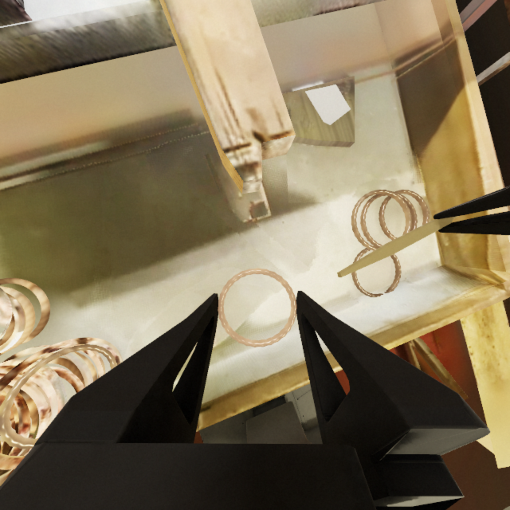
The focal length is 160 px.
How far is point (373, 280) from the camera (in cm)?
17.8
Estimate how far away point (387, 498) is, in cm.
4.2
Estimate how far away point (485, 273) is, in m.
0.17
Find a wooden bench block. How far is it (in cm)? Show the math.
Location: (242, 120)
Endpoints: (198, 99), (274, 70)
Apparent span = sqrt((274 - 198)^2 + (99 - 70)^2) = 81 px
Actual span: about 2.9 cm
Depth = focal length * actual span / apparent span = 160 * 2.9 / 81 = 5.7 cm
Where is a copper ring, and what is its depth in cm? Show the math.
Location: (249, 272)
Endpoints: (257, 267), (257, 347)
Apparent span = 347 - 267 = 80 px
Actual span: about 5.6 cm
Depth = focal length * actual span / apparent span = 160 * 5.6 / 80 = 11.2 cm
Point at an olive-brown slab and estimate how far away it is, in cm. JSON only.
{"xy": [300, 106], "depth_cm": 15.9}
